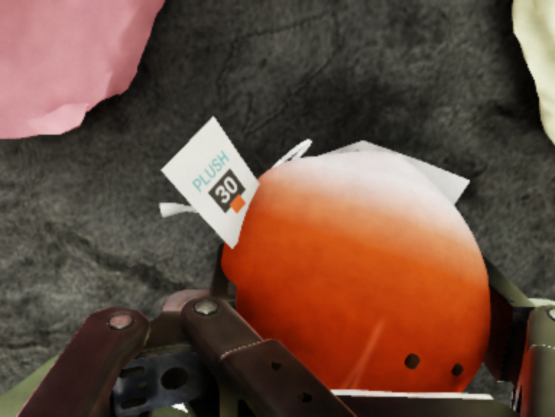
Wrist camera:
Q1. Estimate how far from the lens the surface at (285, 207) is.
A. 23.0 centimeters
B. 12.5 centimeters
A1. B

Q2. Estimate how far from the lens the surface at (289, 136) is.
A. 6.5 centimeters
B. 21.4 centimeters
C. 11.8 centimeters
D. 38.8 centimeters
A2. B

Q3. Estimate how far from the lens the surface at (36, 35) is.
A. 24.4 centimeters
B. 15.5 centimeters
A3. B

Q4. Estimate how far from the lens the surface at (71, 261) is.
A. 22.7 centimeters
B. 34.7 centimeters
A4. A

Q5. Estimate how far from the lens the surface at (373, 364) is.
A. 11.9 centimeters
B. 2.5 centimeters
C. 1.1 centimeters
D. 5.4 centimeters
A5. A

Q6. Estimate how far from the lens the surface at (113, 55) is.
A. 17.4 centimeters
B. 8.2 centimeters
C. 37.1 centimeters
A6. A

